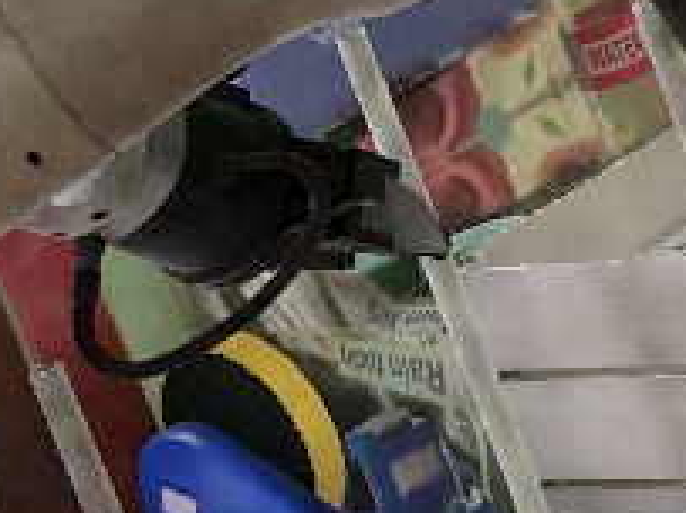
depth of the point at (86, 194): 2.38 m.
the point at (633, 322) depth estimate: 2.57 m.
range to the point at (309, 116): 2.70 m.
